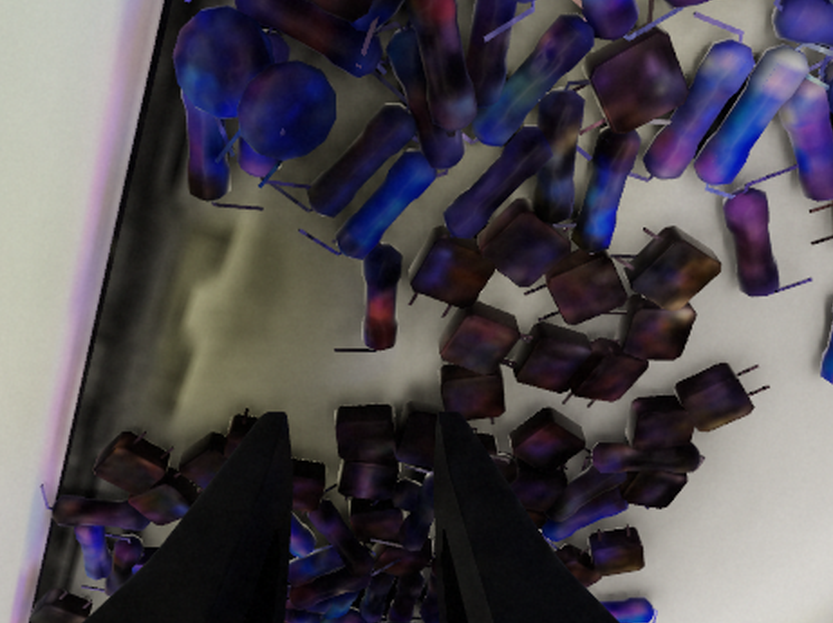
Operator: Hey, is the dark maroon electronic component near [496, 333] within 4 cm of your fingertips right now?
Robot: Yes
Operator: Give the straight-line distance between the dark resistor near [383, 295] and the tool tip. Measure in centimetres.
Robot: The distance from the fingertips to the dark resistor near [383, 295] is 2.1 cm.
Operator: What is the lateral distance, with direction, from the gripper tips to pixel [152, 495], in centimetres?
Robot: With respect to the gripper tips, the lateral displacement of pixel [152, 495] is 3.8 cm left.
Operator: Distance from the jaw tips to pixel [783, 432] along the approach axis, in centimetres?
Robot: Pixel [783, 432] lies ahead of the gripper tips, along the gripper axis, by 2.0 cm.
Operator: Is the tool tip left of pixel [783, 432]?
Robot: Yes
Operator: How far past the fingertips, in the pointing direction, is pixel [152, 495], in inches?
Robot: Projected onto the approach axis, the distance from the fingertips to pixel [152, 495] comes to 0.5 in.
